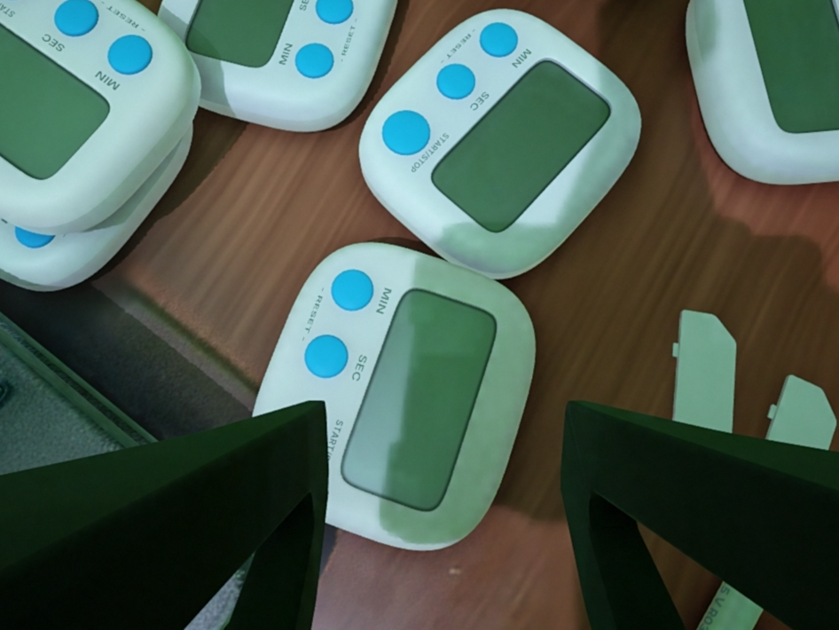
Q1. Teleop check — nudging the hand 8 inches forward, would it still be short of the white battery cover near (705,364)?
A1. Nope

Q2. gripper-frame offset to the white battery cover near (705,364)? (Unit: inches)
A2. 3.1 inches to the right, then 1.0 inches down, then 3.4 inches forward

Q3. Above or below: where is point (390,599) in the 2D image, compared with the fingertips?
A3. Below

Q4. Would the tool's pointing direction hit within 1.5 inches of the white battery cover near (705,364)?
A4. Nope

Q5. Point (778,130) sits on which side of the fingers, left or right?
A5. Right

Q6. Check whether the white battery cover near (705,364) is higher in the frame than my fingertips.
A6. Yep

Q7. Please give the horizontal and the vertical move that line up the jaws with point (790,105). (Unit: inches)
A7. 4.1 inches to the right, then 1.8 inches up

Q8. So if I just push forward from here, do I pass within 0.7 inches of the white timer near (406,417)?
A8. Nope

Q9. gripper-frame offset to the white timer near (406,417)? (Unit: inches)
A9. 0.2 inches to the left, then 1.2 inches down, then 2.5 inches forward

